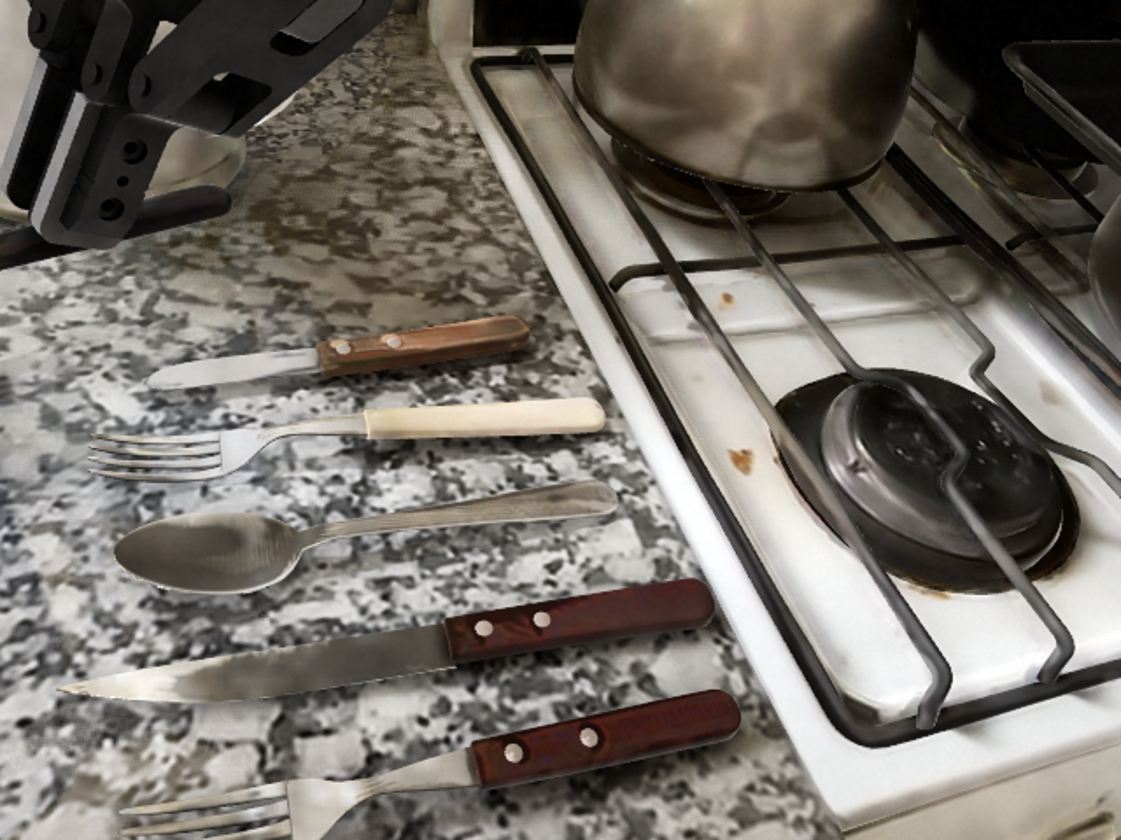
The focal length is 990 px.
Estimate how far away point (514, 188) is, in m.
0.545
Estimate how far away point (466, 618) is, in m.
0.329
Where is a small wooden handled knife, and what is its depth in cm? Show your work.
Position in the image: (284, 364)
Endpoints: (145, 386), (530, 330)
Span in pixels = √((530 - 145)² + (386 - 330)²) = 389 px
Actual span ≈ 15.7 cm
Depth = focal length × actual span / span in pixels = 990 × 15.7 / 389 = 40.0 cm
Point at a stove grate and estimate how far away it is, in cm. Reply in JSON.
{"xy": [794, 637], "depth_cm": 36.5}
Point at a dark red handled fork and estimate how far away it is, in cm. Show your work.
Position in the image: (587, 744)
Endpoints: (172, 834), (740, 717)
Span in pixels = √((740 - 172)² + (834 - 717)²) = 580 px
Actual span ≈ 17.2 cm
Depth = focal length × actual span / span in pixels = 990 × 17.2 / 580 = 29.4 cm
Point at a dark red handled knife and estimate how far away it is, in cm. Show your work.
Position in the image: (361, 665)
Endpoints: (109, 698), (714, 599)
Span in pixels = √((714 - 109)² + (698 - 599)²) = 613 px
Actual span ≈ 19.6 cm
Depth = focal length × actual span / span in pixels = 990 × 19.6 / 613 = 31.7 cm
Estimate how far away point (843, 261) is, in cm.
58.5
